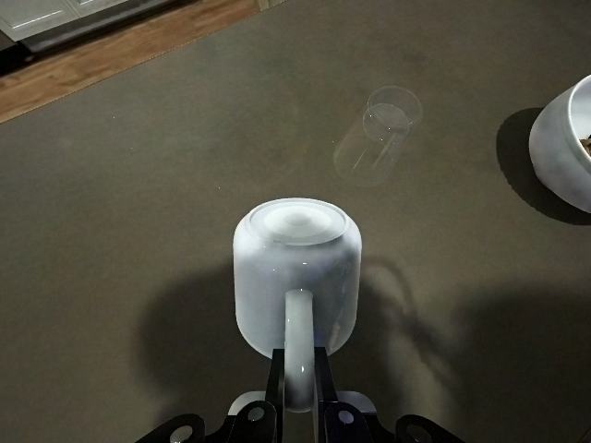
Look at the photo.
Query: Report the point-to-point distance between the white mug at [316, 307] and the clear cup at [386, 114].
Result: That's roughly 17.0 centimetres.
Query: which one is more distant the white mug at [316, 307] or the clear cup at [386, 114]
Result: It would be the clear cup.
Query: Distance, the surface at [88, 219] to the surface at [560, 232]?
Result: They're about 54.8 centimetres apart.
